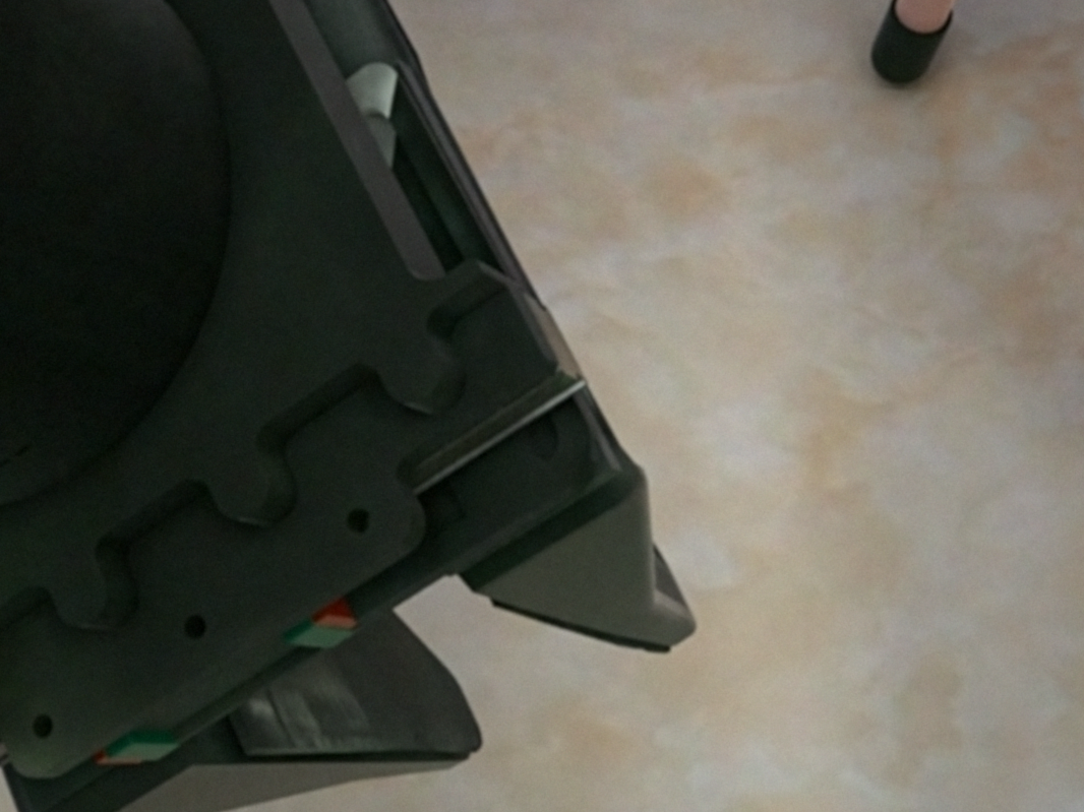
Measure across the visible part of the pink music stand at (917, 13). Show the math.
Actual size ≈ 1.9 cm
Opposite edges: (890, 2), (948, 27)
Size in pixels = √((948 − 890)² + (27 − 2)²) = 63 px
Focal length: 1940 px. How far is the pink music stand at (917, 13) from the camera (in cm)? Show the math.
Depth = focal length × actual size ÷ size in pixels = 1940 × 1.9 ÷ 63 = 58.5 cm
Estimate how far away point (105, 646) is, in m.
0.192
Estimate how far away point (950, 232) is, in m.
0.564
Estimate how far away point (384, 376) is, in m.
0.175
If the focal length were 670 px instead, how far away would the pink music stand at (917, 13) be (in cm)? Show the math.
Depth = focal length × actual size ÷ size in pixels = 670 × 1.9 ÷ 63 = 20.2 cm
